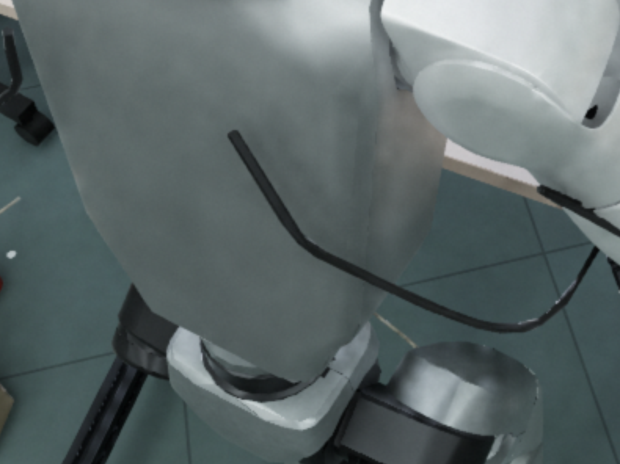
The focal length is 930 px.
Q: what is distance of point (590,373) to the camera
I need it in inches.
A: approximately 53.9 inches
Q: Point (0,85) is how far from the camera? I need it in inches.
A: approximately 67.8 inches
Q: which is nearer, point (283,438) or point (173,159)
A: point (173,159)
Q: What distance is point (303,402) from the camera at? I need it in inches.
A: approximately 25.2 inches
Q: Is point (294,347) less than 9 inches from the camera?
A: no
